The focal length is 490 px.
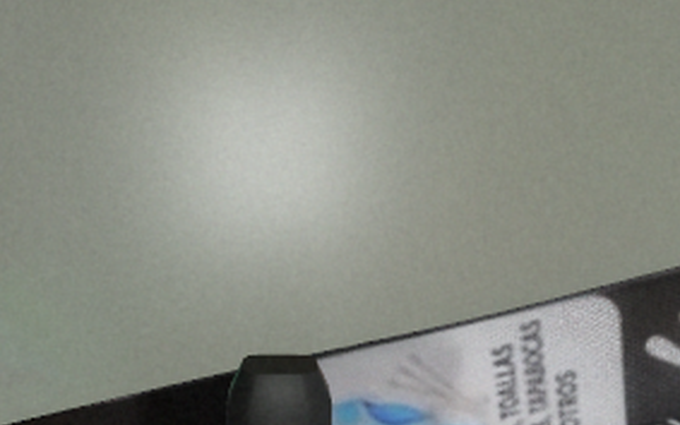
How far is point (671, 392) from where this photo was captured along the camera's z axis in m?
0.177

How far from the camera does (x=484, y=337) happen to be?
16.4 cm

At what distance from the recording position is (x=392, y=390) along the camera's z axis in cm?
16.4

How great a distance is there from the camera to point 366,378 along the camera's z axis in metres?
0.162

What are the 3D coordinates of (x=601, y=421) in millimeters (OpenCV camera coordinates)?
(89, 75, 176)

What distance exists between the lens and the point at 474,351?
16.5 cm

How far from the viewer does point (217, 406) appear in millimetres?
158

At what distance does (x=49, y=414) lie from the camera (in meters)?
0.151

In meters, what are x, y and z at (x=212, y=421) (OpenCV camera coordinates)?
(-0.047, 0.075, 0.159)

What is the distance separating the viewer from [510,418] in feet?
0.563

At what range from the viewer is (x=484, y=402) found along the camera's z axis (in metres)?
0.169

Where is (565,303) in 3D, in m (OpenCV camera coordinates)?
(0.070, 0.032, 0.166)
